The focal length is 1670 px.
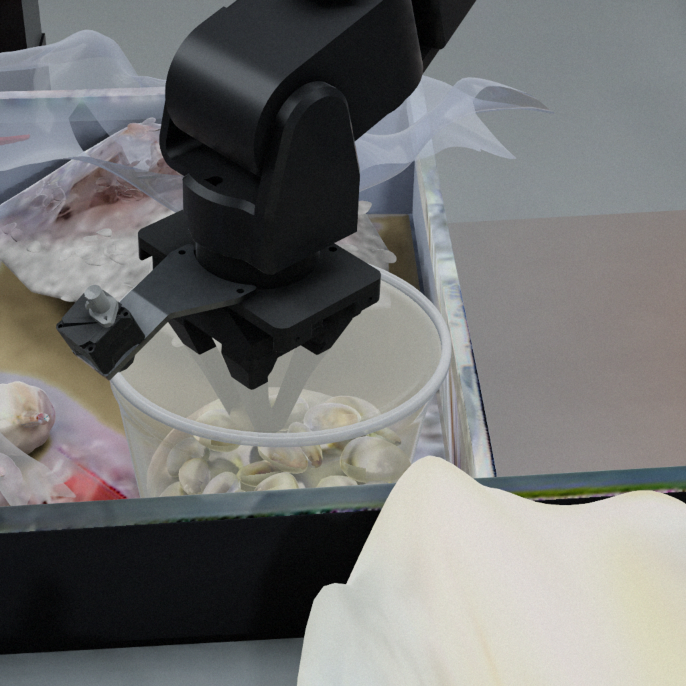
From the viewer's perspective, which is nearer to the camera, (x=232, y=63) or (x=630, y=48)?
(x=232, y=63)

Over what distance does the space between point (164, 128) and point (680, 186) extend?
68.34 inches

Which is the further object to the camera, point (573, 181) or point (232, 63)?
point (573, 181)

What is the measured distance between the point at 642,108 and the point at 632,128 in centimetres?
6.2

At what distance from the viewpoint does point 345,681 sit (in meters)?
0.59

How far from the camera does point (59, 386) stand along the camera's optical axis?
96.8 cm

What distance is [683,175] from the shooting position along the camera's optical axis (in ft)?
7.87

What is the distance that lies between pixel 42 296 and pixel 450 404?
0.28m

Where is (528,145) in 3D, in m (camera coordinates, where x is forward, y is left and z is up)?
(2.457, -0.273, 0.290)

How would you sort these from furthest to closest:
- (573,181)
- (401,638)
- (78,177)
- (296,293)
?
(573,181)
(78,177)
(296,293)
(401,638)

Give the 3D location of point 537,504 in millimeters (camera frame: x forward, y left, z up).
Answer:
(693, -81, -67)

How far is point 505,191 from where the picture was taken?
7.747ft

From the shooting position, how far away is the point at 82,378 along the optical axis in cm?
97.4

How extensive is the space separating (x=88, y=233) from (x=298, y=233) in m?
0.31

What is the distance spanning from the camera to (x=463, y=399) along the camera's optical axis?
0.81m

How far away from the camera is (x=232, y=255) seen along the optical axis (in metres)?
0.73

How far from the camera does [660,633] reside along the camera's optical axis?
646 millimetres

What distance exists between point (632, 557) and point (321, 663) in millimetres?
141

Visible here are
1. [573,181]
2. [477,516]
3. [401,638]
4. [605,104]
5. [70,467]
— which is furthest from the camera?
[605,104]

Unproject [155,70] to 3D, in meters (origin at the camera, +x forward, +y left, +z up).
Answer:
(2.620, 0.294, 0.427)

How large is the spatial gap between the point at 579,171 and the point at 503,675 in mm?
1835

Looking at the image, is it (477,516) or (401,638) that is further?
(477,516)

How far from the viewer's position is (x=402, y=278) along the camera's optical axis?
1054mm
